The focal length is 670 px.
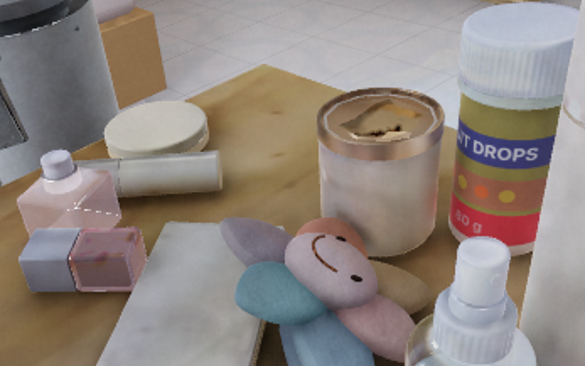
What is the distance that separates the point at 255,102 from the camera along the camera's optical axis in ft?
1.726

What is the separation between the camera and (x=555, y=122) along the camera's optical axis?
315 millimetres

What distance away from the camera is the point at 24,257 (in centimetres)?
33.7

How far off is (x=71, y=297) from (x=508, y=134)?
0.230 meters

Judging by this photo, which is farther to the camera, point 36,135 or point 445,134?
point 36,135

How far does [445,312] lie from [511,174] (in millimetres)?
143

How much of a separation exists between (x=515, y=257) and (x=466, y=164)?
0.187 ft

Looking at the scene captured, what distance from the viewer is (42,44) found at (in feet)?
1.990

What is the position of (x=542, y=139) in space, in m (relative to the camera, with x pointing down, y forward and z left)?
(-0.019, 0.317, -0.110)

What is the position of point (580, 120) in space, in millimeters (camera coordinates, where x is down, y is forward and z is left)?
(-17, 198, -78)

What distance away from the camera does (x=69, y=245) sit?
1.128 ft

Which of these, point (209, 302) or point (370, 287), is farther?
point (209, 302)

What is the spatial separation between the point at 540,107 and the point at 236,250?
0.144 m

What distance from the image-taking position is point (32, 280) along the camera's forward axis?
0.344 meters

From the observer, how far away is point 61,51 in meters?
0.622

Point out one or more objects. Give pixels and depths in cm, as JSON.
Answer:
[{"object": "square pink bottle", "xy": [75, 194], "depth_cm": 36.6}, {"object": "small bottle", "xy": [103, 253], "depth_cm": 33.6}, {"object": "grey cylinder tube", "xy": [182, 174], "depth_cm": 40.8}]

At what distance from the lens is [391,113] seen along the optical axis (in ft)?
1.131

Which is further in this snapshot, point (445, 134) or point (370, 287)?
point (445, 134)
